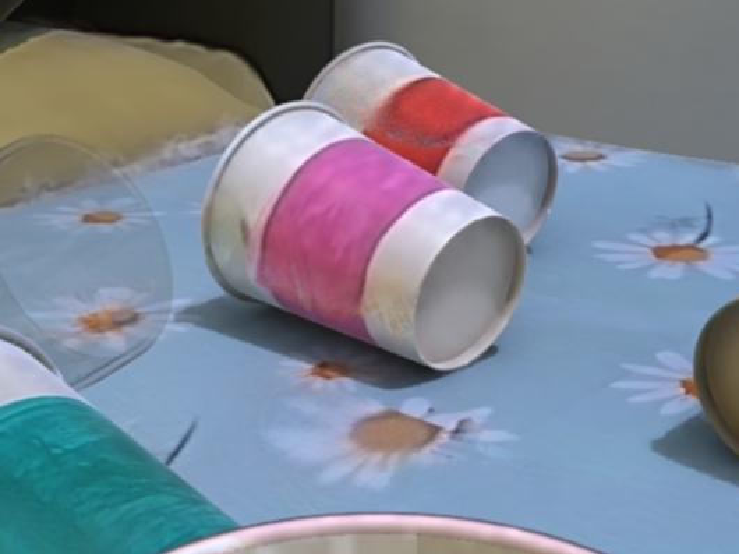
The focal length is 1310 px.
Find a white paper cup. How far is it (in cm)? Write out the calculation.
Location: (379, 253)
Edges: (217, 162), (497, 337)
Span in pixels = sqrt((497 - 217)^2 + (337 - 162)^2) = 330 px
Real span ≈ 11.2 cm
Distance from the camera = focal length * real span / span in pixels = 1310 * 11.2 / 330 = 44.5 cm
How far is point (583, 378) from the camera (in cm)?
41.9
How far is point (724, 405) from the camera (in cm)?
36.4
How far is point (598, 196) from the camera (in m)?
0.61
